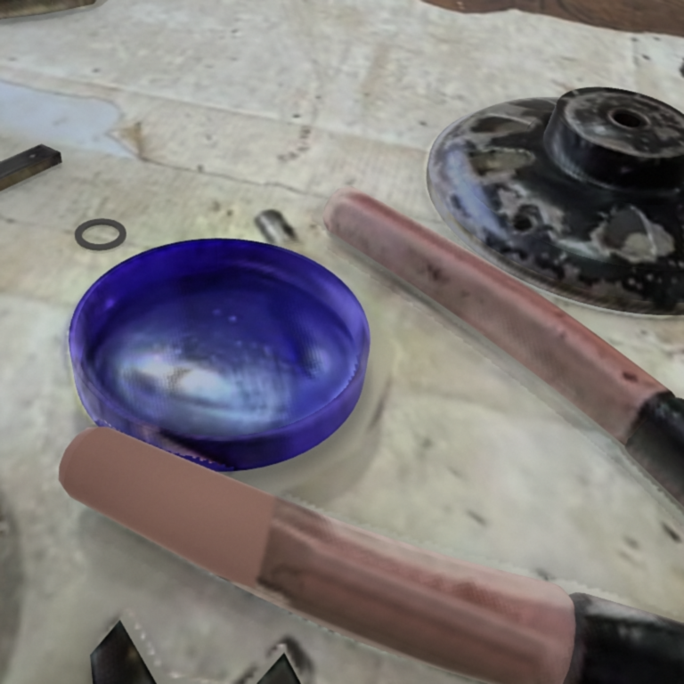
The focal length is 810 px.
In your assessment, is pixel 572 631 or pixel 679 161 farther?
pixel 679 161

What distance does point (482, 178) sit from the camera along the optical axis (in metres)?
0.266

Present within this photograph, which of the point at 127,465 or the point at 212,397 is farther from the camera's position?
the point at 212,397

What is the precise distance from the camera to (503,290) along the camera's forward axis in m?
0.217

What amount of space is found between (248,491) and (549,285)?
0.410ft

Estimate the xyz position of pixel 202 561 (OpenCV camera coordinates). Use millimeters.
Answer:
(-27, 43, 159)

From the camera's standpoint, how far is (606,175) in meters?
0.256

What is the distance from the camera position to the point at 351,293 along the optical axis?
0.719 feet

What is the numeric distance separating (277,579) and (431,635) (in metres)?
0.030

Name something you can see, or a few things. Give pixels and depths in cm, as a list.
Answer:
- round disc (533, 182): 26.1 cm
- pink handled pliers (398, 617): 14.8 cm
- small ring washer (80, 240): 24.0 cm
- blue plastic jar lid (230, 342): 21.4 cm

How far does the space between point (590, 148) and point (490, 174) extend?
3.2cm

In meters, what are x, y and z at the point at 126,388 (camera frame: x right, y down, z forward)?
(-0.053, 0.011, 0.199)

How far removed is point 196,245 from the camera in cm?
22.9

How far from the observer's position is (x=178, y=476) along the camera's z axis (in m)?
0.162

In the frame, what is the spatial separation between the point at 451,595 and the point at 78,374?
9.8 cm

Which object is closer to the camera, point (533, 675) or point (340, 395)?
point (533, 675)

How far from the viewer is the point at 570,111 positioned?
0.268 m

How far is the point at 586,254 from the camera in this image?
24.3 cm
